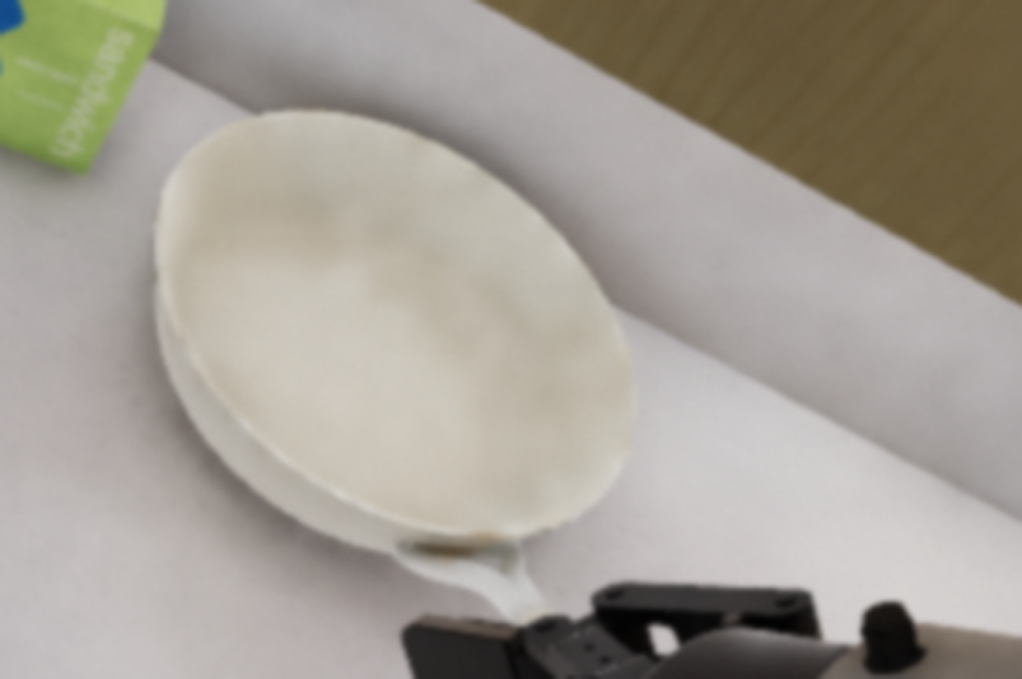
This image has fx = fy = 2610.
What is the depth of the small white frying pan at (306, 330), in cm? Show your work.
Real span ≈ 16.6 cm
Edge pixels: (154, 229), (626, 456)
Apparent span = sqrt((626 - 154)^2 + (456 - 229)^2) = 524 px
Depth = focal length * real span / apparent span = 2610 * 16.6 / 524 = 82.7 cm
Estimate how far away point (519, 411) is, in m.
0.87
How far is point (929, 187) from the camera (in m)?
0.45
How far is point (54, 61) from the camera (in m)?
0.81
